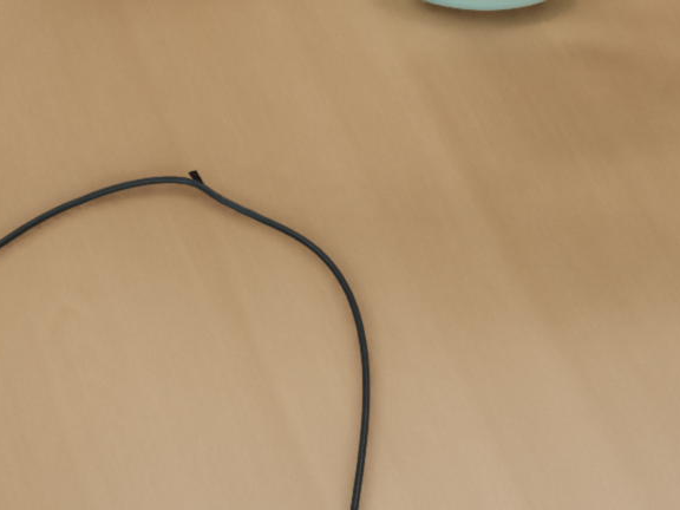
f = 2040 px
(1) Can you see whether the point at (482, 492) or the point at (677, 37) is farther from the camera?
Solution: The point at (677, 37) is further away.
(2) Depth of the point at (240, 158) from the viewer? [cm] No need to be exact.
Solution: The point at (240, 158) sits about 116 cm away.
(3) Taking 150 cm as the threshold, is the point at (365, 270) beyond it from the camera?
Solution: nope
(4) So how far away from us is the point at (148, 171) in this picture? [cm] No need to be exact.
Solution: Roughly 115 cm from the viewpoint.
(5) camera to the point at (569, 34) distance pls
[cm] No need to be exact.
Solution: The depth is 126 cm.
